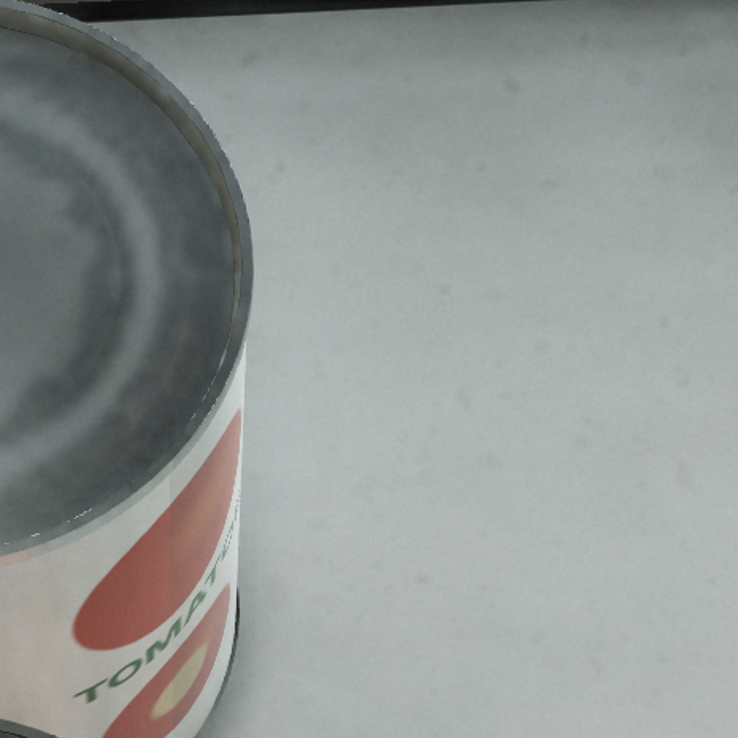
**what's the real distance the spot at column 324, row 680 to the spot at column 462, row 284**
7 centimeters

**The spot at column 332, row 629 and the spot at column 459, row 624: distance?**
2 centimeters

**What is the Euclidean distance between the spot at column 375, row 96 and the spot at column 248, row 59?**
2 centimeters

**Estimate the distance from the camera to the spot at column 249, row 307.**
33 centimeters

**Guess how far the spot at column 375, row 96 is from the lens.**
47 centimeters

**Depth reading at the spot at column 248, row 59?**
47 centimeters

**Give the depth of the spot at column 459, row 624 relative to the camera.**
43 centimeters

